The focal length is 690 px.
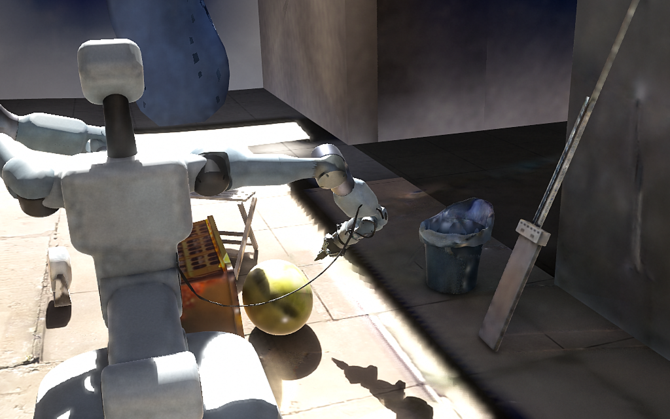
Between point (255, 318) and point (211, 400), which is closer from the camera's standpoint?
point (211, 400)

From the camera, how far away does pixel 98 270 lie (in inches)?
69.67

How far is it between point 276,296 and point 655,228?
4.089 feet

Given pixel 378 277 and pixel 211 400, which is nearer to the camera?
pixel 211 400

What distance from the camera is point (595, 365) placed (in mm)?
2224

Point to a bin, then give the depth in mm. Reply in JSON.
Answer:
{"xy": [449, 243], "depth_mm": 2642}

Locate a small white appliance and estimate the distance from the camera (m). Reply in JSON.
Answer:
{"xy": [62, 291], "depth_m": 2.593}

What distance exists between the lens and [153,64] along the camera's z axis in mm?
3347

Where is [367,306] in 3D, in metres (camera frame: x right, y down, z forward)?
(0.124, 0.371, 2.657)

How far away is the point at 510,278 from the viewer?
91.46 inches

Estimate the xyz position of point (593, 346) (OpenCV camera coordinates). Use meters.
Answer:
(0.871, 0.459, 2.339)

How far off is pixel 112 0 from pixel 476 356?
2272 mm

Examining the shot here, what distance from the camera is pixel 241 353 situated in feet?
6.099

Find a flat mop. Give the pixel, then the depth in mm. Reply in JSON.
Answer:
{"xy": [504, 294], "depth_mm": 2334}

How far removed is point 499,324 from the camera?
231.7 centimetres

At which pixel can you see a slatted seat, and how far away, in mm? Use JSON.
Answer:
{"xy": [239, 198], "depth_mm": 2967}

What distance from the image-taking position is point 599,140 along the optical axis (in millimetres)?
2425

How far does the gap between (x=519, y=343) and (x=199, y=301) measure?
1090 millimetres

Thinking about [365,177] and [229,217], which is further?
[365,177]

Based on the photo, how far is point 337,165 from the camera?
6.387 ft

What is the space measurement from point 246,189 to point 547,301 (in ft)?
6.629
